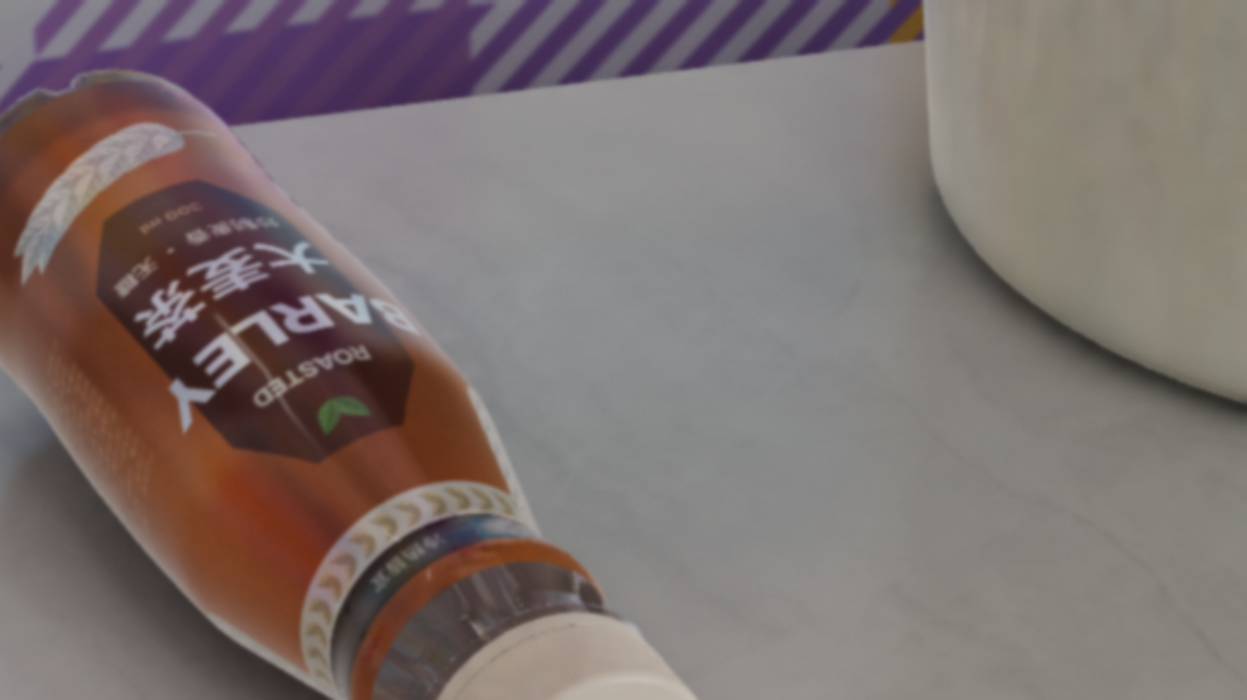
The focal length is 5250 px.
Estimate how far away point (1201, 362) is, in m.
0.865
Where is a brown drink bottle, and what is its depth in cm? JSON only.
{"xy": [133, 228], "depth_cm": 81.5}
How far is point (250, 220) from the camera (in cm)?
81.2
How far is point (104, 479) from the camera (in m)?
0.809
